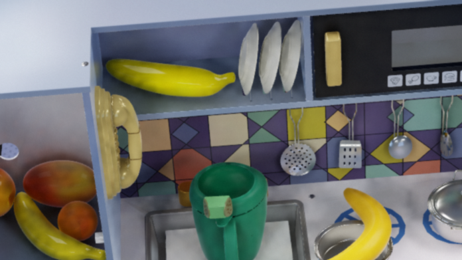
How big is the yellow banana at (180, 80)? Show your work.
Real size ≈ 15.1 cm
Edge pixels: (108, 72), (224, 86)
Size in pixels = √((224 - 108)² + (86 - 72)²) = 117 px
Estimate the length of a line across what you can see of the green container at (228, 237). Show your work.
Real size ≈ 8.3 cm
Edge pixels: (199, 242), (263, 233)
Size in pixels = √((263 - 199)² + (242 - 233)²) = 65 px
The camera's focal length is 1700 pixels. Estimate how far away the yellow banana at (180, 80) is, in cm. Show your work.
Distance = focal length × real size / size in pixels = 1700 × 15.1 / 117 = 219.4 cm
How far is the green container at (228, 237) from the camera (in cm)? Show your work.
Distance = focal length × real size / size in pixels = 1700 × 8.3 / 65 = 217.1 cm
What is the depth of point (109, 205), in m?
2.094
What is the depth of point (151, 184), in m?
2.307
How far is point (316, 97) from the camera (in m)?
2.097
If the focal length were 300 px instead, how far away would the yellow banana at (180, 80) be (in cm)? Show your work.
Distance = focal length × real size / size in pixels = 300 × 15.1 / 117 = 38.7 cm
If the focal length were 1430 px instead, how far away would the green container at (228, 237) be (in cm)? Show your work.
Distance = focal length × real size / size in pixels = 1430 × 8.3 / 65 = 182.6 cm
